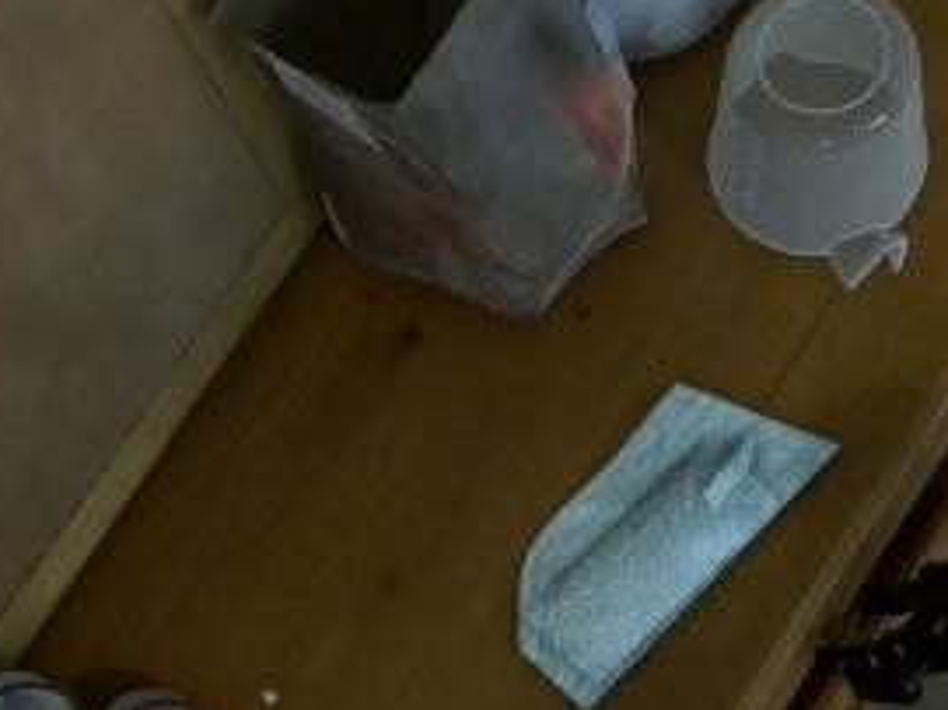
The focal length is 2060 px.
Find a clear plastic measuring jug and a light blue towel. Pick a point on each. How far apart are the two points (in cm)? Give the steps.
Clear plastic measuring jug: at (799, 61), depth ≈ 113.5 cm
Light blue towel: at (648, 536), depth ≈ 118.5 cm
Gap across the image ≈ 27.2 cm
Depth gap = 118.5 - 113.5 = 5.0 cm
Total distance = sqrt(gap across the image^2 + depth gap^2) = sqrt(27.2^2 + 5.0^2) = 27.7 cm
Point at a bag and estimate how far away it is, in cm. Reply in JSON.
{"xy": [425, 141], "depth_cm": 105.3}
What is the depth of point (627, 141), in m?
1.16
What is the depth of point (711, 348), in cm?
123.2
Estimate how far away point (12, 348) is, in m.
1.09
